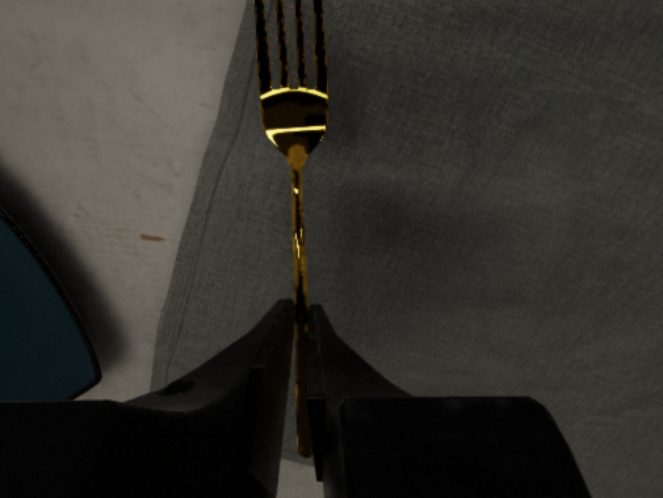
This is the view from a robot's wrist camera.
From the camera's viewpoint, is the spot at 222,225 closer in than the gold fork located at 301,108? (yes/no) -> No
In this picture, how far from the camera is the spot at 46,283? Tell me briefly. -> The depth of the spot at 46,283 is 18.4 cm.
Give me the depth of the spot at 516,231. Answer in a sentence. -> In camera coordinates, the spot at 516,231 has a depth of 19.1 cm.
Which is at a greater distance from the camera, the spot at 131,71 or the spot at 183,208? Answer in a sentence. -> Checking the spot at 131,71 against the spot at 183,208, the farther from the camera turns out to be the spot at 183,208.
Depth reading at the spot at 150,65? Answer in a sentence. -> Relative to the camera, the spot at 150,65 sits at a depth of 16.0 cm.
